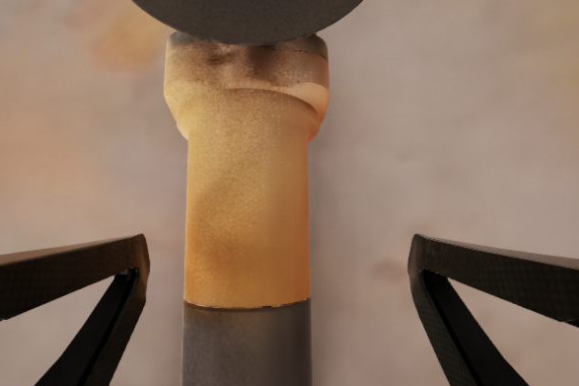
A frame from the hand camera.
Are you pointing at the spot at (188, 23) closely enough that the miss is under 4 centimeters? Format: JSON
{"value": false}
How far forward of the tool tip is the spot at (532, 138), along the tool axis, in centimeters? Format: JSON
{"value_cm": 10.2}
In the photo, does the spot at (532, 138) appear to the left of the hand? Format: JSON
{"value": false}
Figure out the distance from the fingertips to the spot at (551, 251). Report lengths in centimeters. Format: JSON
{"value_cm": 18.2}
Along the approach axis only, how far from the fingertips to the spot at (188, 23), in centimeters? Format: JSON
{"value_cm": 2.1}
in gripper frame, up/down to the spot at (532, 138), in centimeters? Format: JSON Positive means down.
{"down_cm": -2.3}
